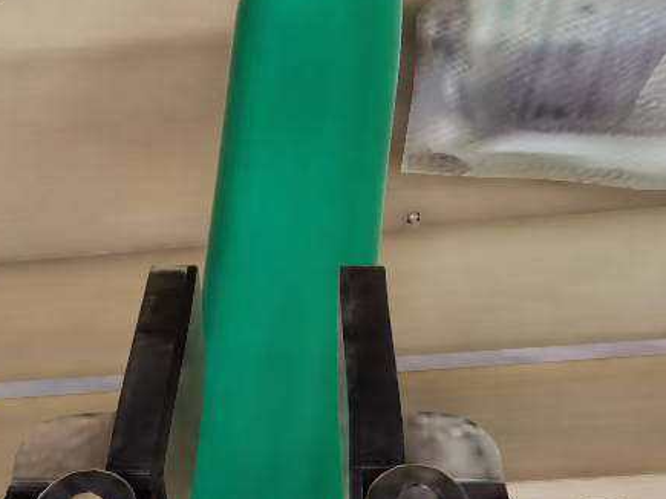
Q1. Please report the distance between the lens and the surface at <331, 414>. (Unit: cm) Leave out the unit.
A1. 24.9

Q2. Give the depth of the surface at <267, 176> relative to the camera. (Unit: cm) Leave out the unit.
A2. 25.8

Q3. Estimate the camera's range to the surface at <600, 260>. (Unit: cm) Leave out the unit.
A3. 39.0

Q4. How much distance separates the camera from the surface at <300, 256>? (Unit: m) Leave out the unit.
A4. 0.253

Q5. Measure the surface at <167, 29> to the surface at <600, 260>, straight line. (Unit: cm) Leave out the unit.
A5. 18.7

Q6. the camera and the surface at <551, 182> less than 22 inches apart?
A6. Yep.

